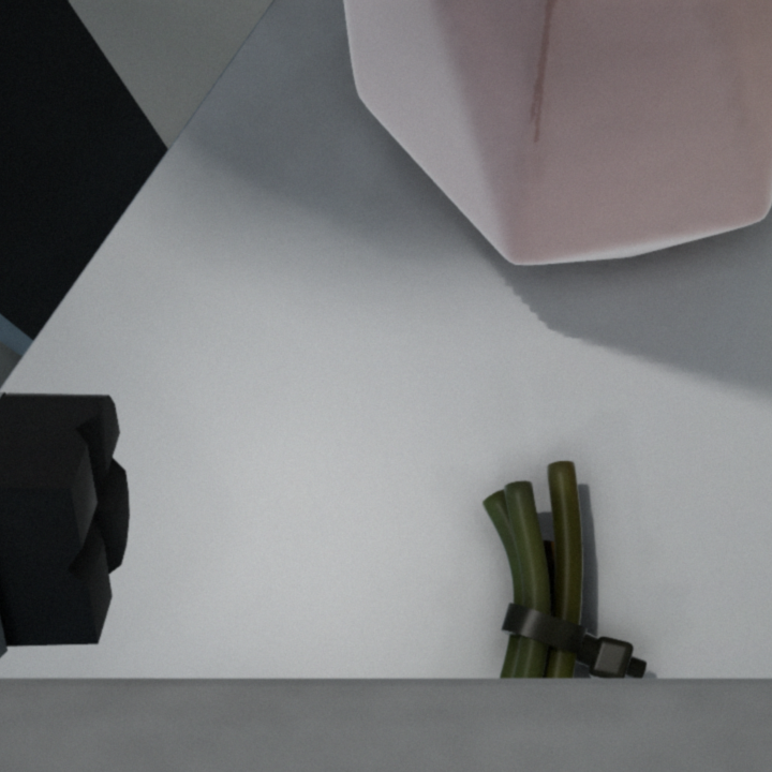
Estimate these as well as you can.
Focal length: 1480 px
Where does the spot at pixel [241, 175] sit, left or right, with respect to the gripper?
left
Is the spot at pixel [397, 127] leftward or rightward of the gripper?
left
